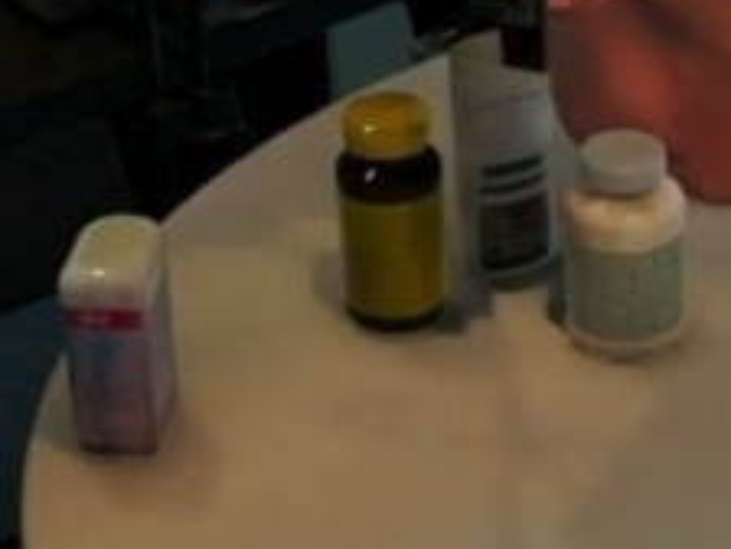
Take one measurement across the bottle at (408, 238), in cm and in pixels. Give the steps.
Actual size ≈ 4.9 cm
Opposite edges: (340, 242), (446, 237)
Size in the image = √((446 - 340)² + (242 - 237)²) = 106 px
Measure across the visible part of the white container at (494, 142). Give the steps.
Actual size ≈ 4.7 cm
Opposite edges: (453, 188), (551, 185)
Size in the image = √((551 - 453)² + (188 - 185)²) = 98 px
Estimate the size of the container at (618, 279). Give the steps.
Actual size ≈ 7.9 cm
Opposite edges: (622, 192), (628, 356)
Size in the image = √((628 - 622)² + (356 - 192)²) = 164 px
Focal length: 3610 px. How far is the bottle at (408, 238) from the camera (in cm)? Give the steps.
Distance = focal length × actual size / size in the image = 3610 × 4.9 / 106 = 166.9 cm
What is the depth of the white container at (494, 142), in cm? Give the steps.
Distance = focal length × actual size / size in the image = 3610 × 4.7 / 98 = 173.1 cm
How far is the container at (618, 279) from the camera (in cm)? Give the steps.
Distance = focal length × actual size / size in the image = 3610 × 7.9 / 164 = 173.9 cm
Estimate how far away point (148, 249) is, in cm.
158.8
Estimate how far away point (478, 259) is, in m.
1.718
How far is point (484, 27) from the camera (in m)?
2.063
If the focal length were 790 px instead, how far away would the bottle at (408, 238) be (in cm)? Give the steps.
Distance = focal length × actual size / size in the image = 790 × 4.9 / 106 = 36.5 cm
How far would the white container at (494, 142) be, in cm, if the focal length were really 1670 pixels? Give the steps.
Distance = focal length × actual size / size in the image = 1670 × 4.7 / 98 = 80.1 cm
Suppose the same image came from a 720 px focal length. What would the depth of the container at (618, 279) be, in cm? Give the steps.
Distance = focal length × actual size / size in the image = 720 × 7.9 / 164 = 34.7 cm
